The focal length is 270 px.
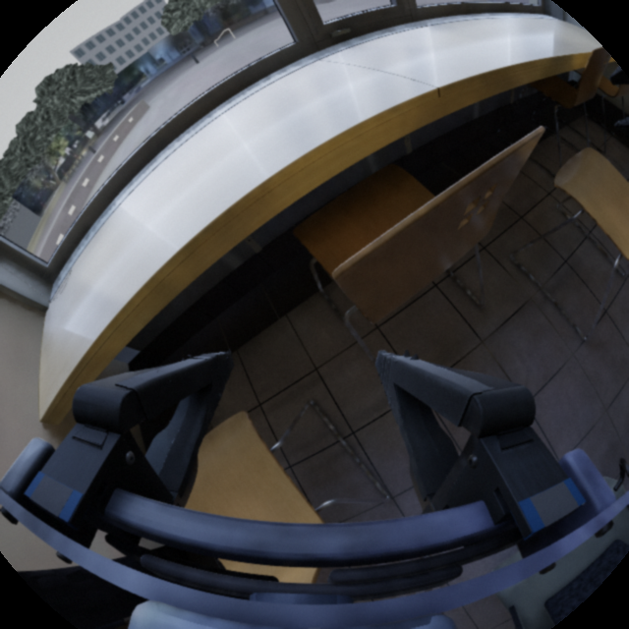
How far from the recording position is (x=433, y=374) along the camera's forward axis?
7.0cm

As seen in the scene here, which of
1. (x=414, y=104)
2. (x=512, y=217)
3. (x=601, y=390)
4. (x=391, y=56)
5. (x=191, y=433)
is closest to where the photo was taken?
(x=191, y=433)

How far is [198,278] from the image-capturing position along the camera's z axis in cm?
112.2

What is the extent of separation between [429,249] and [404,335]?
0.730 metres

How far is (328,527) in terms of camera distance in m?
0.039

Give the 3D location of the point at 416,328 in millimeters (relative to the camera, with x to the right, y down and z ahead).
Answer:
(395, 55, 1003)

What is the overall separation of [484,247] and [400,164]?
0.556m

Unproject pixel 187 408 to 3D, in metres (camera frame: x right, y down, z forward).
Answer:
(-0.052, 0.038, 0.098)

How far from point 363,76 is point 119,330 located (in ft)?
3.129

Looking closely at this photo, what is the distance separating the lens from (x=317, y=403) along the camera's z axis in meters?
1.038

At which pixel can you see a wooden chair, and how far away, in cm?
[234,445], 61.3 cm

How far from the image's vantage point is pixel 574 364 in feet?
2.301

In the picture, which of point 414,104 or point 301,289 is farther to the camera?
point 301,289

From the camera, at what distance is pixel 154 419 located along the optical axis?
122.1 centimetres

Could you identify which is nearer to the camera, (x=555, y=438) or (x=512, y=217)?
(x=555, y=438)

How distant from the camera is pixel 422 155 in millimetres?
1137

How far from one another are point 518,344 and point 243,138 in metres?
1.152

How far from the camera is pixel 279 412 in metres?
1.080
